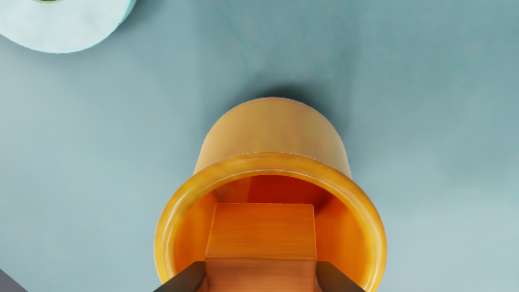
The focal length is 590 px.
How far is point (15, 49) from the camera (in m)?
0.186
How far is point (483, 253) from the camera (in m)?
0.227
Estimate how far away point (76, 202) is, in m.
0.216
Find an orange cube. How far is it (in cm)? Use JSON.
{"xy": [251, 267], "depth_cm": 13.3}
